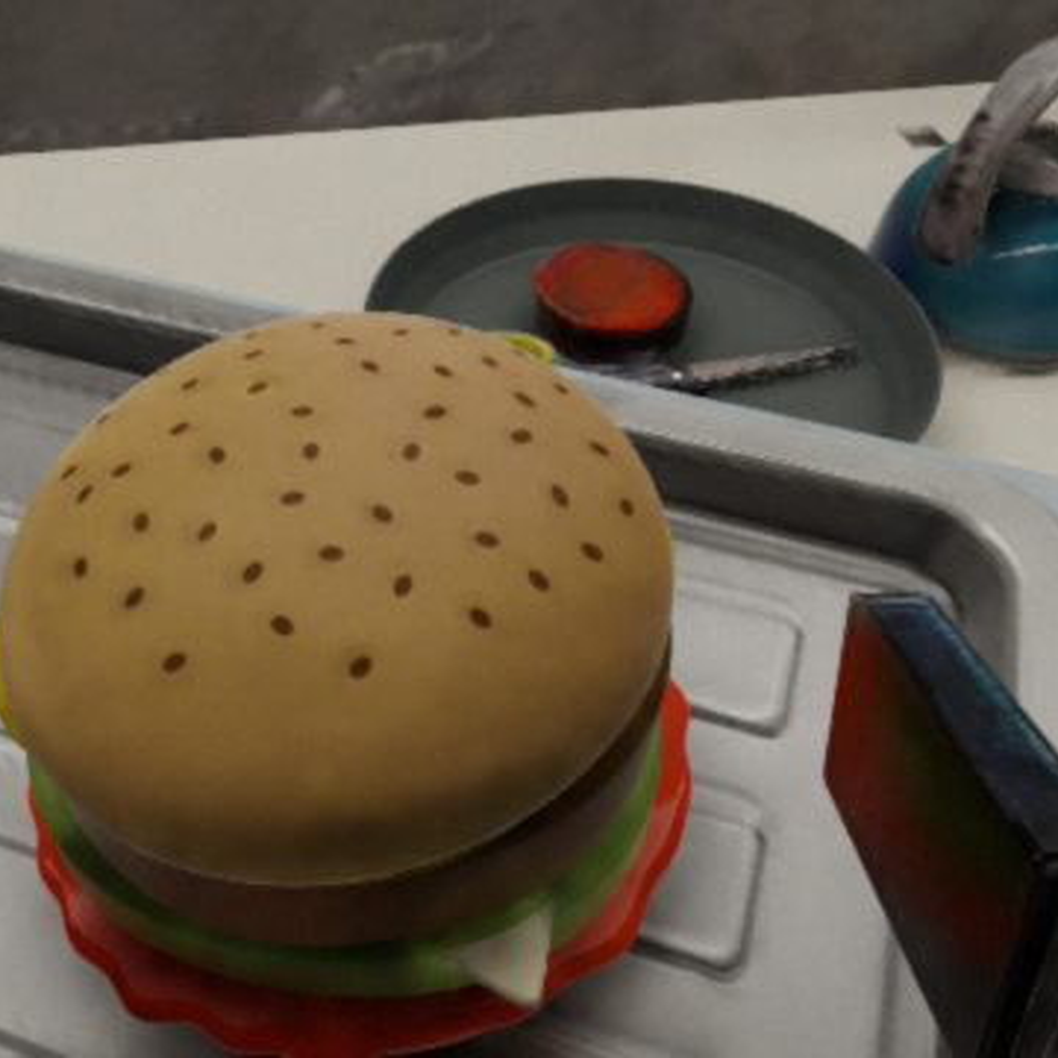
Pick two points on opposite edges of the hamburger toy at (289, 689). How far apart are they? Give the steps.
True span ~ 6.0 cm
Edges: (0, 717), (672, 654)
Apparent span = sqrt((672 - 0)**2 + (717 - 654)**2) = 675 px
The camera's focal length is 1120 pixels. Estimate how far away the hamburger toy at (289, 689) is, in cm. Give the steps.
Distance = focal length * true span / apparent span = 1120 * 6.0 / 675 = 10.0 cm
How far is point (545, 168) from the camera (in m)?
0.653
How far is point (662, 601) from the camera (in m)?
0.106
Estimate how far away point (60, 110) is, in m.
0.928
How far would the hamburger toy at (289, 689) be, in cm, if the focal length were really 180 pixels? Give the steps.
Distance = focal length * true span / apparent span = 180 * 6.0 / 675 = 1.6 cm
